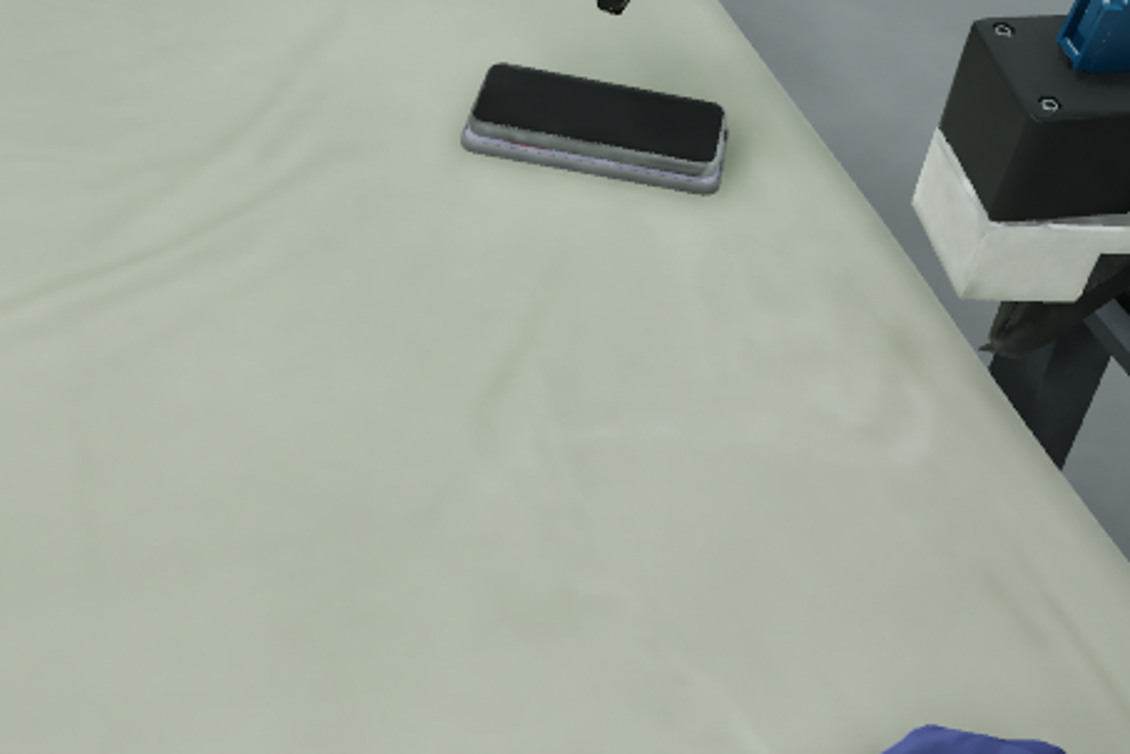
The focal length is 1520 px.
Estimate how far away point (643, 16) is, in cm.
108.9
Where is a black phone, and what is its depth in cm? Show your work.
Position in the image: (678, 150)
Opposite edges: (478, 96), (721, 143)
Size in the image = sqrt((721 - 478)^2 + (143 - 96)^2) = 248 px
True size: about 15.4 cm
Distance from the camera = focal length * true size / size in the image = 1520 * 15.4 / 248 = 94.4 cm
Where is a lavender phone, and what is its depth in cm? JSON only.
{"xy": [526, 153], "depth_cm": 92.5}
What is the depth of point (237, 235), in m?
0.841
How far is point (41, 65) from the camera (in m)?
0.935
